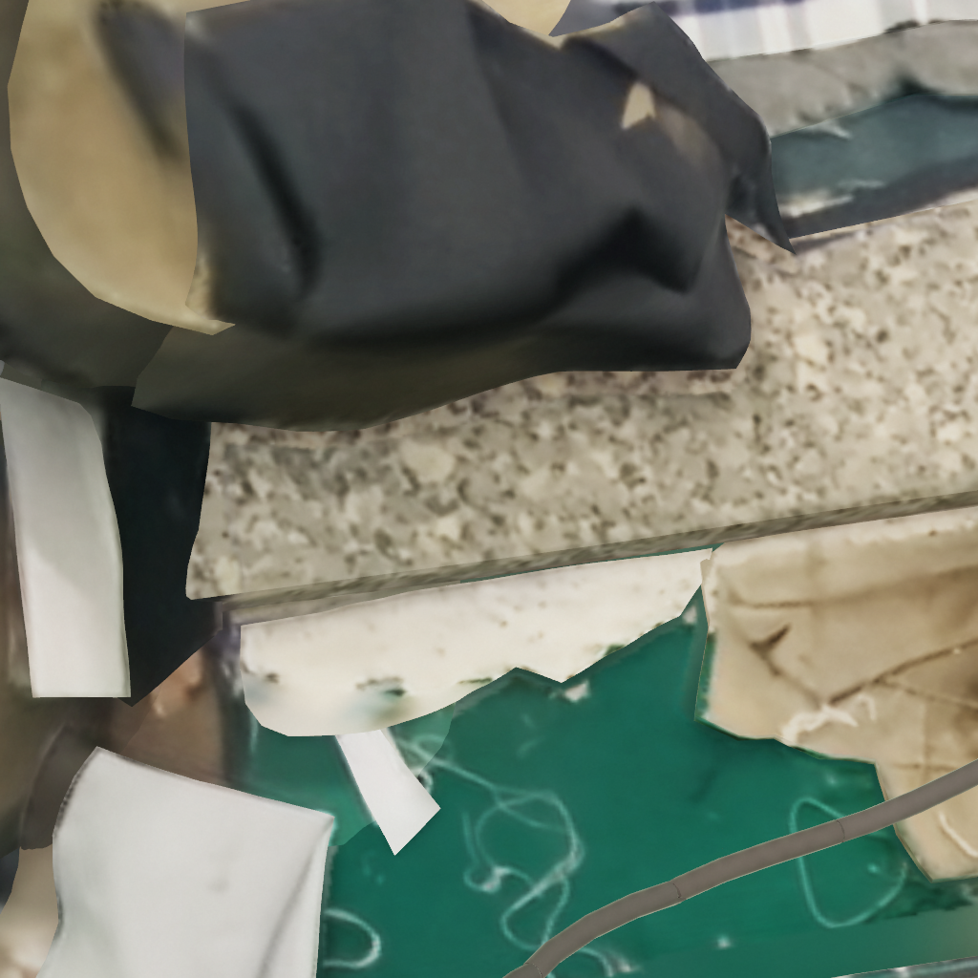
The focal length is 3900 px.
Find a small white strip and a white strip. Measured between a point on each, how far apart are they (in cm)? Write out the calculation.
Small white strip: at (373, 778), depth ≈ 136.4 cm
White strip: at (87, 629), depth ≈ 132.7 cm
Offset across the image ≈ 11.0 cm
Depth offset = 136.4 − 132.7 = 3.7 cm
Straight-line distance = √(offset across the image² + depth offset²) = √(11.0² + 3.7²) = 11.6 cm
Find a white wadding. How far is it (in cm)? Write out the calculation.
Position in the image: (556, 614)
Edges: (243, 691), (689, 600)
Size in pixels = √((689 − 243)² + (691 − 600)²) = 455 px
Physical size ≈ 16.1 cm
Distance from the camera = focal length × physical size / size in pixels = 3900 × 16.1 / 455 = 138.0 cm
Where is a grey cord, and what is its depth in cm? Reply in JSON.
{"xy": [647, 896], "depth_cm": 104.6}
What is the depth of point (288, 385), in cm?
134.3
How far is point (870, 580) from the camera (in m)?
1.38
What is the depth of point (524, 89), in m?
1.34
